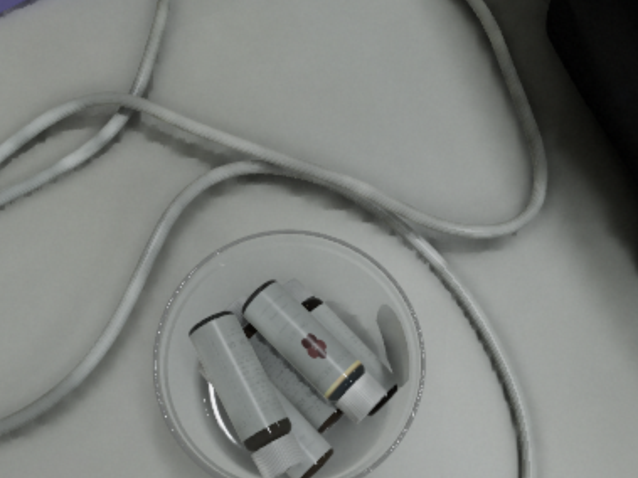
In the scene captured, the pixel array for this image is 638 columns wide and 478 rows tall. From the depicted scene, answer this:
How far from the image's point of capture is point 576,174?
40.9cm

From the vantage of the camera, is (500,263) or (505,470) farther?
(500,263)

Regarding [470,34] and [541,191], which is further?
[470,34]

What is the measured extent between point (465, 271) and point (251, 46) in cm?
19.0

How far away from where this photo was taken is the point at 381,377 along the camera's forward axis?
340mm

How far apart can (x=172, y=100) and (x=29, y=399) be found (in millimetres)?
186

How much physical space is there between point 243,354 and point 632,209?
0.240 meters

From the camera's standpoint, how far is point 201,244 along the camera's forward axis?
0.393 metres

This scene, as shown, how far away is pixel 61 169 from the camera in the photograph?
401 mm

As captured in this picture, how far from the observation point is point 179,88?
428 mm

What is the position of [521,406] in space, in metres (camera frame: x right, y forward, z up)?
(0.104, 0.353, -0.086)

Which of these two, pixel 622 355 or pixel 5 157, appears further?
pixel 5 157

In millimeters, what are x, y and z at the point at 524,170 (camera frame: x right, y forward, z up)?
(120, 409, 40)

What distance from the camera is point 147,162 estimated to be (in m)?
0.411

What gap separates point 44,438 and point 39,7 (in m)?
0.261

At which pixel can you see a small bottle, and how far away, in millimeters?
(300, 339), 326 millimeters

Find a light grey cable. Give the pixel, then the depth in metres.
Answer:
[128,101], 0.393 metres

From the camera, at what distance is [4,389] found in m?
0.365

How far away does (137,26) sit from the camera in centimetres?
44.3
